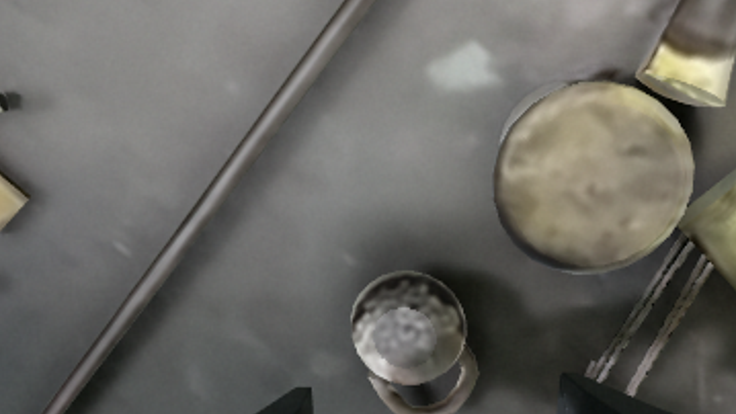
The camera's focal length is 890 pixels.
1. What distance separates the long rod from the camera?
16.5 centimeters.
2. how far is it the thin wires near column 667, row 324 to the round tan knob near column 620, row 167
4.9 centimeters.
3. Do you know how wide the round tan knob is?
3.3 centimeters.
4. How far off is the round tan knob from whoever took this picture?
14.2 centimeters.
